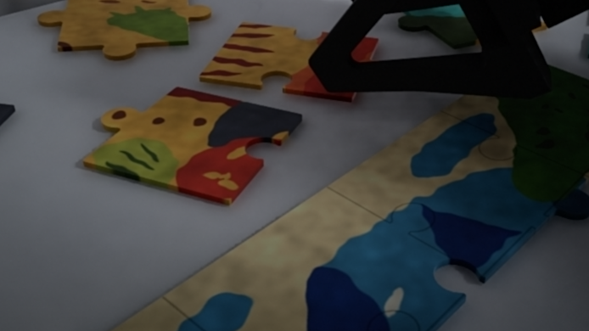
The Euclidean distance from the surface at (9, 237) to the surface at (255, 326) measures 3 in.
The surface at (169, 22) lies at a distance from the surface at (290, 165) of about 5 in.
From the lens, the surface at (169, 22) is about 12 in away.
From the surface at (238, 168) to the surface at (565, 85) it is 5 in.
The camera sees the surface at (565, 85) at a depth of 11 in.
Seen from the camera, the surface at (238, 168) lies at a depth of 9 in.
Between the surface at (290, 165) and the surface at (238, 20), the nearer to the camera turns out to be the surface at (290, 165).
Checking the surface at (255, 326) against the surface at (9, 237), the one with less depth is the surface at (255, 326).
